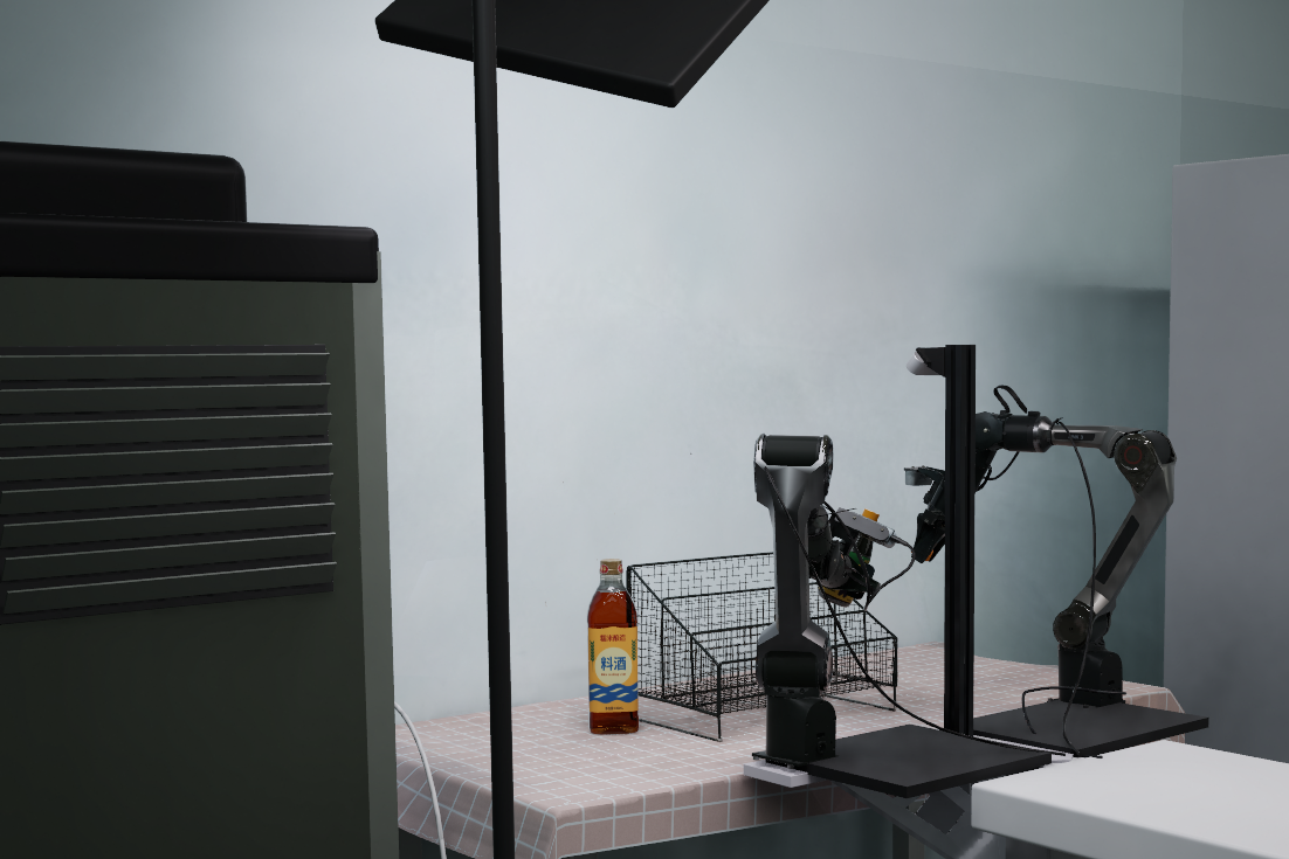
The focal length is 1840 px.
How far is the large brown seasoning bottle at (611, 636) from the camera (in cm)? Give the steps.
Physical size ≈ 23.6 cm
Endpoints: (611, 575), (613, 733)
Apparent size = √((613 − 611)² + (733 − 575)²) = 158 px
Depth = focal length × physical size / apparent size = 1840 × 23.6 / 158 = 274.8 cm
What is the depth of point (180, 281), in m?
2.098
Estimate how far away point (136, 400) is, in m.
2.063
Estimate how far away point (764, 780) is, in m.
2.444
